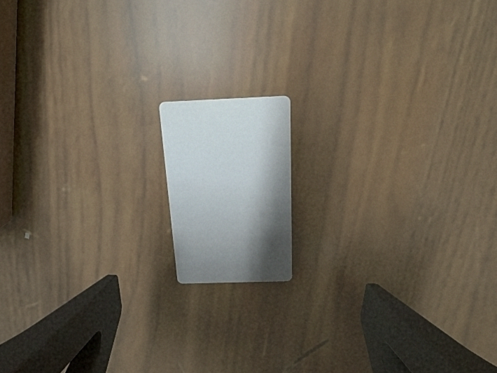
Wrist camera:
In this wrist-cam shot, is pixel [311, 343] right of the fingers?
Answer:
Yes
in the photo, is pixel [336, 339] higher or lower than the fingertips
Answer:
Lower
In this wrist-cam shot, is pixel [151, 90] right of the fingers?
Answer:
No
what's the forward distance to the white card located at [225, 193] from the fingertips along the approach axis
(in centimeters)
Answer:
5.3
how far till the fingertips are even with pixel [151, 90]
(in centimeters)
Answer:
6.0
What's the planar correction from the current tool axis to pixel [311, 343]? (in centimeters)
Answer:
right by 3.6 / down by 7.7
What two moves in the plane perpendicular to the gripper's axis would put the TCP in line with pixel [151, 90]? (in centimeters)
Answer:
left by 3.8 / up by 4.9
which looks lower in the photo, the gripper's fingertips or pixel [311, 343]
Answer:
Pixel [311, 343]
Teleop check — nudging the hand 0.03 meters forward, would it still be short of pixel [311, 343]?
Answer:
Yes
